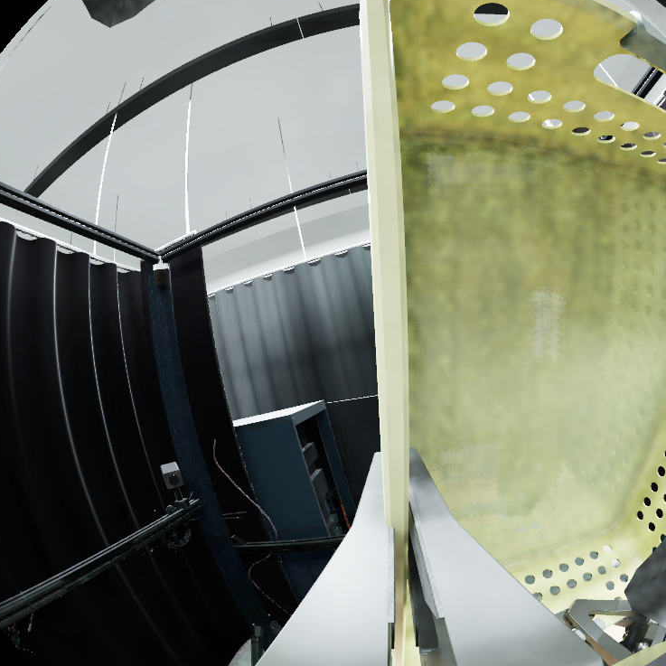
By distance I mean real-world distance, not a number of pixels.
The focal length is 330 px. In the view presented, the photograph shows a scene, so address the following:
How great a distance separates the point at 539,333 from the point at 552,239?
0.141ft

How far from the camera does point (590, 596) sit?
0.389ft

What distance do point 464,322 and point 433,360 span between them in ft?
0.07

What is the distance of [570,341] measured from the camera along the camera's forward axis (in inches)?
4.93

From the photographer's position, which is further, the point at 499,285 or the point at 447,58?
the point at 499,285

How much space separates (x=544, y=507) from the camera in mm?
153

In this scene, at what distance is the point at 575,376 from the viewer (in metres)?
0.13

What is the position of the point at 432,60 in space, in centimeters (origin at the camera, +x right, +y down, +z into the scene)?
(2.4, -7.4, 6.4)

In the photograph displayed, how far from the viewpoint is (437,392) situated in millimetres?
135

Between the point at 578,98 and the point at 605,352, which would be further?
the point at 605,352

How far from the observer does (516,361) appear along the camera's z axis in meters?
0.13

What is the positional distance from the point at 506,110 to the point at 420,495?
0.407ft

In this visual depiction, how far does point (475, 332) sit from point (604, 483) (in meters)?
0.16

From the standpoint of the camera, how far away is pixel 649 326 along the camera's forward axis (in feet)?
0.39

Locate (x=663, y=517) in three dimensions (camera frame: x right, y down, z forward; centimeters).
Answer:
(22.4, 13.0, 11.3)

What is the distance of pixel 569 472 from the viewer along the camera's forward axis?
146 millimetres

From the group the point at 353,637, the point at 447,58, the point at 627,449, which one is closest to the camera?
the point at 353,637
